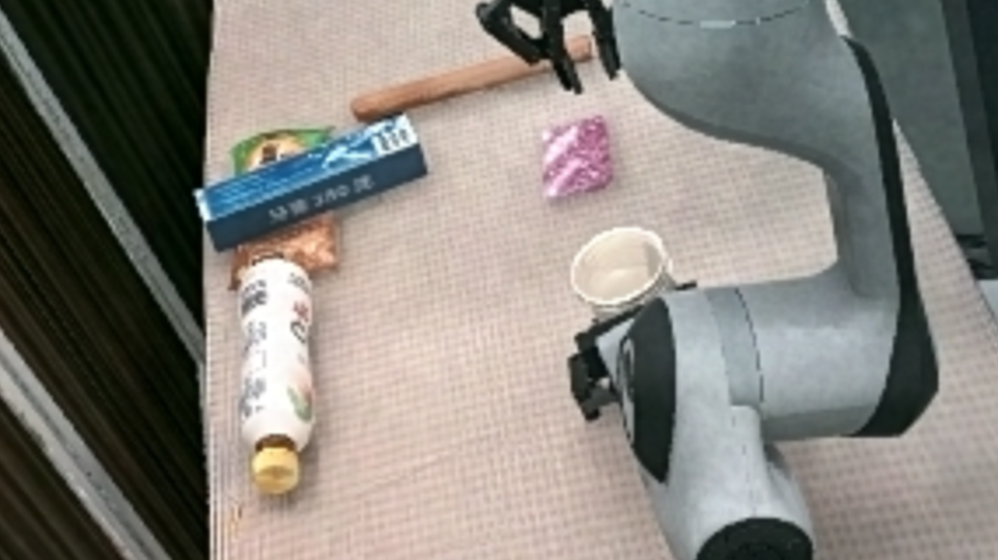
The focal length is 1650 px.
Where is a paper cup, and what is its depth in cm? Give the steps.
Position in the image: (611, 260)
Edges: (585, 300), (650, 234)
Span in the image = √((650 - 585)² + (300 - 234)²) = 93 px
Actual span ≈ 7.0 cm
Depth = focal length × actual span / span in the image = 1650 × 7.0 / 93 = 124.2 cm
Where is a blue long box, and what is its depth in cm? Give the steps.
Position in the image: (302, 183)
Edges: (203, 223), (419, 143)
Span in the image = √((419 - 203)² + (223 - 143)²) = 230 px
Actual span ≈ 21.1 cm
Depth = focal length × actual span / span in the image = 1650 × 21.1 / 230 = 151.4 cm
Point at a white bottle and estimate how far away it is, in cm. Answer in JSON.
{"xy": [274, 351], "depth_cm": 135.7}
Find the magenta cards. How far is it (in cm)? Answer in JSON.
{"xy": [586, 159], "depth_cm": 146.7}
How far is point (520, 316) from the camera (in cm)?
136.8
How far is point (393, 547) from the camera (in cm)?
124.1
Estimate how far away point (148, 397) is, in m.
2.051
